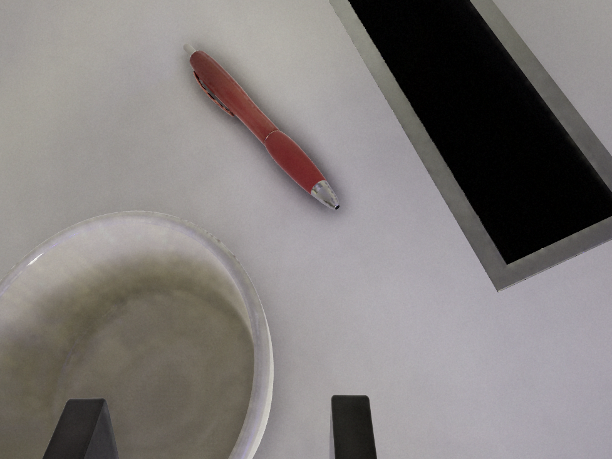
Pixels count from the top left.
Along the viewing direction, how far away is the red pen located at (213, 81)? Answer: 32.6 centimetres
Under 70 centimetres from the camera, the surface at (383, 204)? Reply YES or NO. Answer: YES
From the surface at (458, 41), how far is the red pen located at (213, 81)? Answer: 14.9 centimetres
Can you tell me which is farther away, the surface at (174, 350) or the surface at (459, 10)? Answer: the surface at (459, 10)
